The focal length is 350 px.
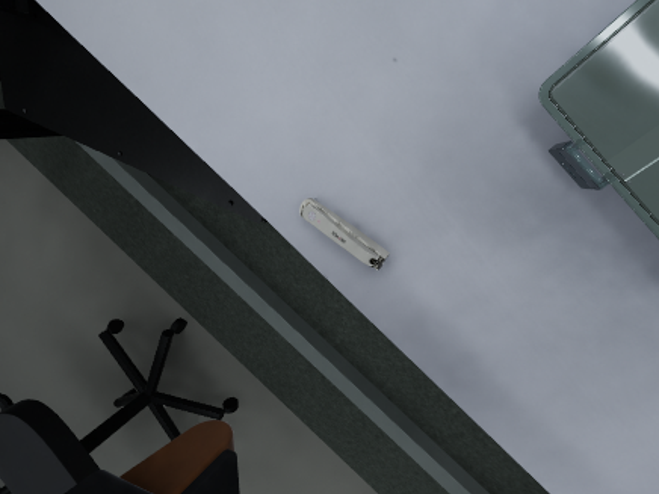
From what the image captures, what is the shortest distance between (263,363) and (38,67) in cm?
101.6

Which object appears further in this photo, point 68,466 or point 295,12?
point 68,466

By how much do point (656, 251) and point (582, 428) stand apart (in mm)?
126

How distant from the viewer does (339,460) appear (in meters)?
1.335

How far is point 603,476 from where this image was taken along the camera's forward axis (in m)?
0.218

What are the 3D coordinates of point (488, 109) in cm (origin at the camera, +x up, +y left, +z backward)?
(7.5, -8.8, -17.6)

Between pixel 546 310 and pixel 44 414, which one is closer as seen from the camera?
pixel 546 310

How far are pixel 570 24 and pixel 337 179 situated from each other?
5.83 inches

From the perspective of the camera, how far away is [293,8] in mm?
205

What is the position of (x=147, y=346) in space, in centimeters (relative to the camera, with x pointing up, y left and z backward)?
(-40.2, 72.2, -161.1)

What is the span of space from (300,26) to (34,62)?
71.9 cm

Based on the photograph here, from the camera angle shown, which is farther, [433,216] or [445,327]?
[445,327]

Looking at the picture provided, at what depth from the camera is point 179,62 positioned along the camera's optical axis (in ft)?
0.838

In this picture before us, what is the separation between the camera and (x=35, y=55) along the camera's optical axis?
68.1 centimetres

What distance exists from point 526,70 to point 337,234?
141 mm

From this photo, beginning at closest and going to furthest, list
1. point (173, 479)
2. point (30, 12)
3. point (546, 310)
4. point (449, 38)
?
point (173, 479) < point (449, 38) < point (546, 310) < point (30, 12)

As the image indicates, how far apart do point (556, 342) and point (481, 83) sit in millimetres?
160

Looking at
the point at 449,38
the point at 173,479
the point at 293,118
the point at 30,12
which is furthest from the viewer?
the point at 30,12

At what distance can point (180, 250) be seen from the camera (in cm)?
131.2

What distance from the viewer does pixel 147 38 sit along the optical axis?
26.0cm

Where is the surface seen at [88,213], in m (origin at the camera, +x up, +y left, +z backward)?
(0.138, 0.877, -1.467)

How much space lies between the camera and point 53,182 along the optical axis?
4.892ft

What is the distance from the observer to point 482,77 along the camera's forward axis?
0.564 ft
